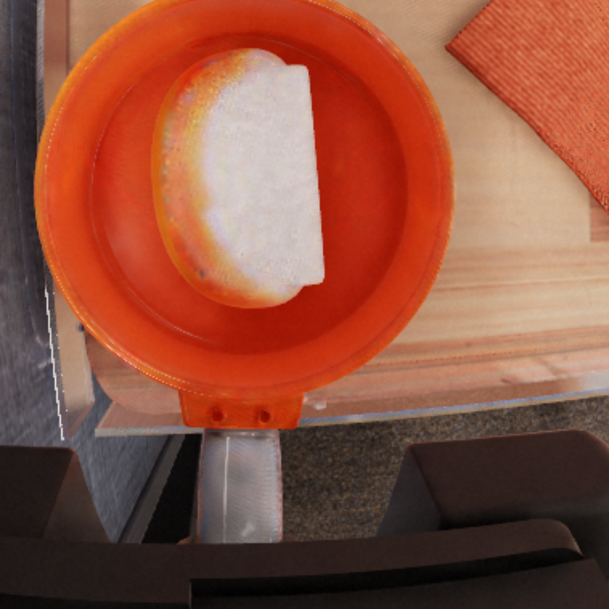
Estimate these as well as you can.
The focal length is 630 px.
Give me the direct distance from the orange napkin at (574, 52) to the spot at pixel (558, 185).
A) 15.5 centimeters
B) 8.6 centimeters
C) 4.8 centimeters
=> C
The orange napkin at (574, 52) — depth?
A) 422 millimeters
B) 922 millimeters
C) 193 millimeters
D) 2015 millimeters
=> C
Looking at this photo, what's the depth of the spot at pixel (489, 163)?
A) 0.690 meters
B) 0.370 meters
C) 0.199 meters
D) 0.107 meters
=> C
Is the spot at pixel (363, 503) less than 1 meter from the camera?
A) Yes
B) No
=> A
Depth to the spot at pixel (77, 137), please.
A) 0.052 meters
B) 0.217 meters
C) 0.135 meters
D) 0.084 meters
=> C
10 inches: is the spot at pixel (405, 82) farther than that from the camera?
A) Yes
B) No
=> B
